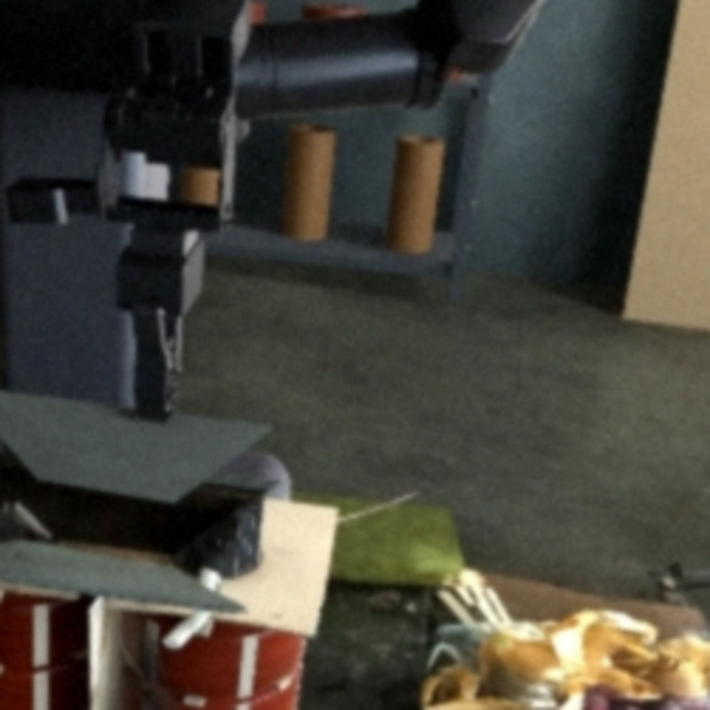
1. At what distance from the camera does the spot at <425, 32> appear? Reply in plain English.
Somewhere near 92.8 centimetres.
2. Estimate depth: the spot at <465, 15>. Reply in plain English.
Somewhere near 89.7 centimetres.
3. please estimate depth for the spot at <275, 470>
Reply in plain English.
Around 165.8 centimetres.
